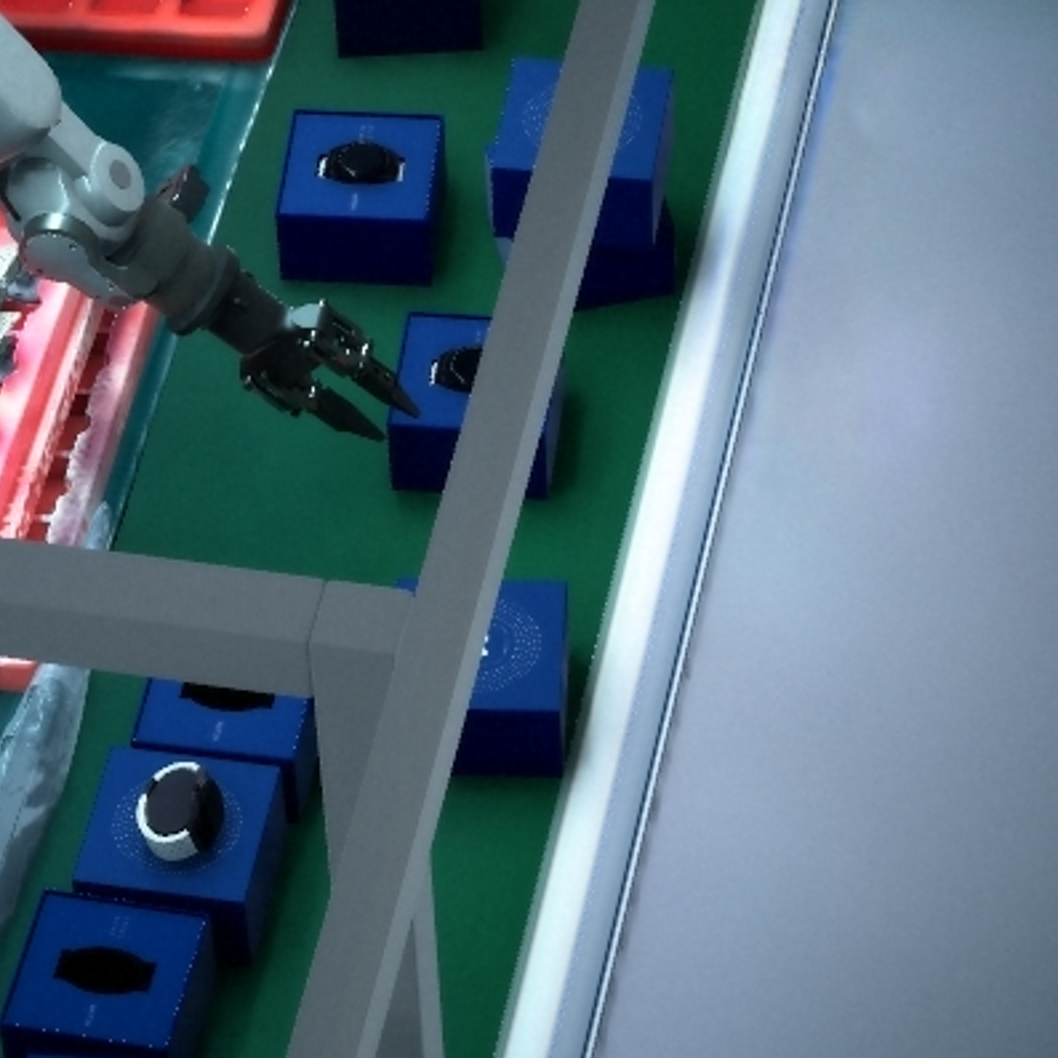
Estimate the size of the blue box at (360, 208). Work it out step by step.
True size ~ 14.1 cm
Opposite edges: (357, 282), (365, 112)
Apparent size = sqrt((365 - 357)**2 + (282 - 112)**2) = 170 px
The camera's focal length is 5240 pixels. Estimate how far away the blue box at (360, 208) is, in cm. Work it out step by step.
Depth = focal length * true size / apparent size = 5240 * 14.1 / 170 = 434.6 cm
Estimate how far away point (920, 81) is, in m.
4.277
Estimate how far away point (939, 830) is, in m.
3.758
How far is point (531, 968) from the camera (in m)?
3.695
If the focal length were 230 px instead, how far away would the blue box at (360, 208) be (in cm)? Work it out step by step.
Depth = focal length * true size / apparent size = 230 * 14.1 / 170 = 19.1 cm
